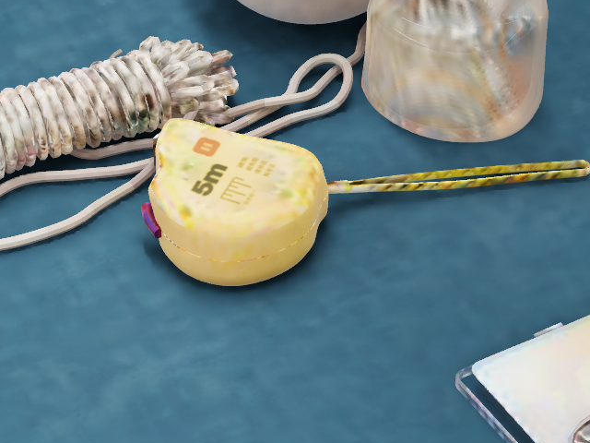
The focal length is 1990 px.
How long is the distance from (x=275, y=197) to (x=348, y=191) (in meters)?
0.05

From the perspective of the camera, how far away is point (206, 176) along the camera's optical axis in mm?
828

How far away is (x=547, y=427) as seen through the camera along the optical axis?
755mm

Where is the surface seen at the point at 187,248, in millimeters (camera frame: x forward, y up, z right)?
(818, -11, -44)

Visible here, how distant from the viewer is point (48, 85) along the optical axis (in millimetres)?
872

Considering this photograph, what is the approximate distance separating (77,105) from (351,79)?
0.429 feet

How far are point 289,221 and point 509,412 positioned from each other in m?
0.12

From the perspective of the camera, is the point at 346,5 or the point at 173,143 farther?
the point at 346,5

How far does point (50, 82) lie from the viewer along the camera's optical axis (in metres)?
0.88

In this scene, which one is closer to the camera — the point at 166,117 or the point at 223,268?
the point at 223,268

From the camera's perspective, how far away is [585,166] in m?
0.88

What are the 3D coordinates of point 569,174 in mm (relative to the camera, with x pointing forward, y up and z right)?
(876, 20, 120)

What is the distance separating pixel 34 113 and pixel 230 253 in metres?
0.12

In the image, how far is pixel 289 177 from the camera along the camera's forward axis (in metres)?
0.83

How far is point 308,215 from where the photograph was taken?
0.82m

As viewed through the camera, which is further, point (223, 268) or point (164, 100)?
point (164, 100)

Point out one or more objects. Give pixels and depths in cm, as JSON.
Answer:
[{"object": "coiled rope", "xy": [62, 106], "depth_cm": 86.8}, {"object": "jar", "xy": [451, 42], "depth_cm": 86.5}, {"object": "yellow tape measure", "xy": [248, 193], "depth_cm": 82.0}]

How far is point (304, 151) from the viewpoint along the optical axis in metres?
0.84
